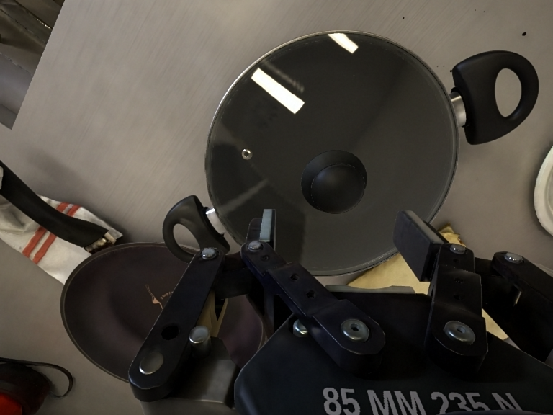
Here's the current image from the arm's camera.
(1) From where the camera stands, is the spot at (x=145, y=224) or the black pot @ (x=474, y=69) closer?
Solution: black pot @ (x=474, y=69)
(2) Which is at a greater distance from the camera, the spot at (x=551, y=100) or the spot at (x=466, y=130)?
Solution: spot at (x=551, y=100)
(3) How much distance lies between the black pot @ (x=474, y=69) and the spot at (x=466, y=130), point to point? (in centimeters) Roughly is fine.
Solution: 6
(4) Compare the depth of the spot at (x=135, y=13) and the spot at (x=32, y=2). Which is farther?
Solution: spot at (x=32, y=2)
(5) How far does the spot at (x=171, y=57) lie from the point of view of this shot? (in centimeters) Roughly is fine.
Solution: 34
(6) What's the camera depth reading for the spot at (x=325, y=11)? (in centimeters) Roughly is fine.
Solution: 32
